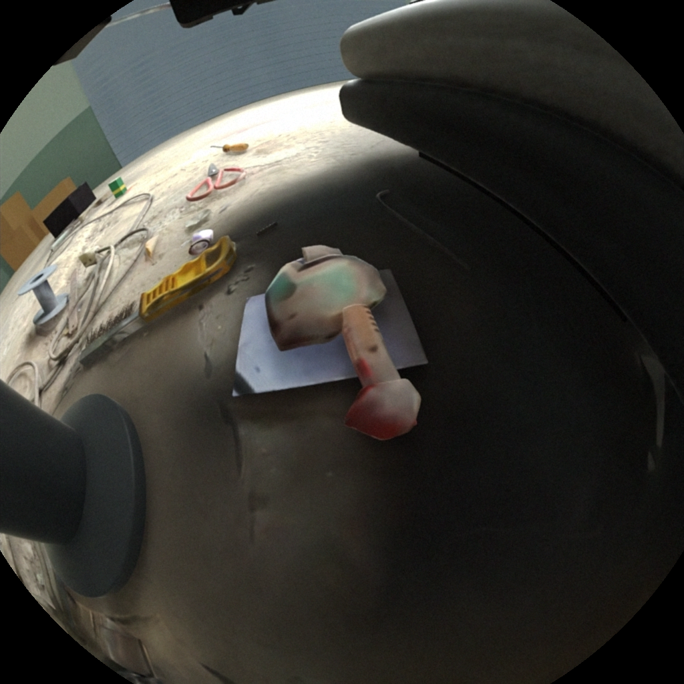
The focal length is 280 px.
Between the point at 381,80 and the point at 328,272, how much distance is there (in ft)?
0.81

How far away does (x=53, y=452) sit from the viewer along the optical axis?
0.273 feet

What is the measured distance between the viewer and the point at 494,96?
10.4cm

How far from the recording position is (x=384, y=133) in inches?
9.04

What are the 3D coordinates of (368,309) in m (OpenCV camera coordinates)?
(0.014, -0.017, 0.141)

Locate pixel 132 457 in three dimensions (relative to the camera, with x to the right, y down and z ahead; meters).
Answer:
(-0.124, 0.068, 0.120)

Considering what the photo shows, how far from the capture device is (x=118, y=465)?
113mm

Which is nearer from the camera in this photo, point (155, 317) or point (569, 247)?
point (569, 247)

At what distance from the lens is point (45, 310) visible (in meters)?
0.26

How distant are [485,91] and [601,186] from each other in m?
0.11

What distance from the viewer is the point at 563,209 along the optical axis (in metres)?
0.09

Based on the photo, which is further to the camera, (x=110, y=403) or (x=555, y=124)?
(x=110, y=403)

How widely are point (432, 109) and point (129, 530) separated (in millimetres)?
327

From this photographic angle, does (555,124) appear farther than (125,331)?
No

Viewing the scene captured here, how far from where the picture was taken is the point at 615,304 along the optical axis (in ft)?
0.42

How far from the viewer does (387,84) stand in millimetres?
179
